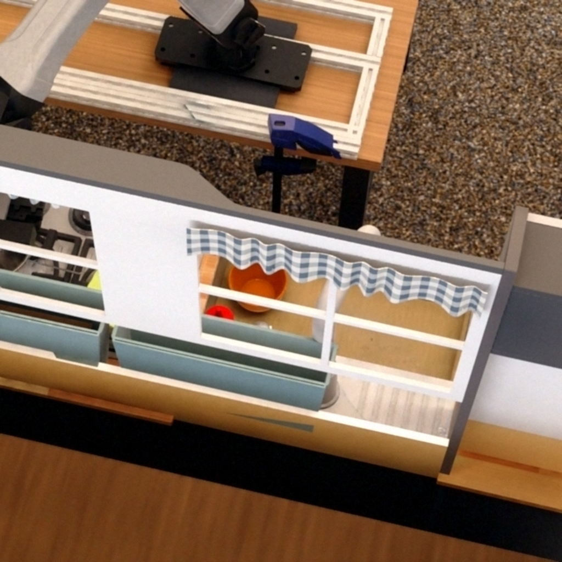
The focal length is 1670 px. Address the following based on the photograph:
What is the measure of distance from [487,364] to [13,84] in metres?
0.583

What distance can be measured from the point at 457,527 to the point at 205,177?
87.4 centimetres

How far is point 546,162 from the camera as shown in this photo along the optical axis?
2.769 meters

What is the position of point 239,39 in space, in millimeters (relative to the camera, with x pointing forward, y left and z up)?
(2077, 52, 301)

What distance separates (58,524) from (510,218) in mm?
1189

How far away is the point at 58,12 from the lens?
1769 mm

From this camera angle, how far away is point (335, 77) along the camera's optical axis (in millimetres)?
2202

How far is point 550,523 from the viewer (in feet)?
6.595

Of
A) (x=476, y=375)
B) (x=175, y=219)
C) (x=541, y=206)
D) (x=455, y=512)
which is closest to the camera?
(x=175, y=219)

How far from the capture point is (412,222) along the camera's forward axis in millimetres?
2711

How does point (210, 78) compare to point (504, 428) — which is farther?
point (210, 78)

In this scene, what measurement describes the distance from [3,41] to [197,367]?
412 mm

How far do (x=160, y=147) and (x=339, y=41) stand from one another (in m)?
0.611

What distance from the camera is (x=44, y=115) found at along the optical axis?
2.786 meters

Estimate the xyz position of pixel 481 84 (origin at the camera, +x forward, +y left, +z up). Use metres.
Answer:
(2.835, -0.340, 0.334)

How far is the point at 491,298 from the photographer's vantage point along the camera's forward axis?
1.540m

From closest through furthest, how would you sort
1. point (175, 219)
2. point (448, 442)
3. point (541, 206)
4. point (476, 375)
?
1. point (175, 219)
2. point (476, 375)
3. point (448, 442)
4. point (541, 206)

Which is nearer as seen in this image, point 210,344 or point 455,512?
point 210,344

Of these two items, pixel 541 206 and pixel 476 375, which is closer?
pixel 476 375

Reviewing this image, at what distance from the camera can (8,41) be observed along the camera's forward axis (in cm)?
178.5

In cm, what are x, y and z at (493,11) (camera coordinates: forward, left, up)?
(290.5, -36.9, 46.9)

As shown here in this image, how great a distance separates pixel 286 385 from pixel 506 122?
3.621ft

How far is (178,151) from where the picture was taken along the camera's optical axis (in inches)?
108.68
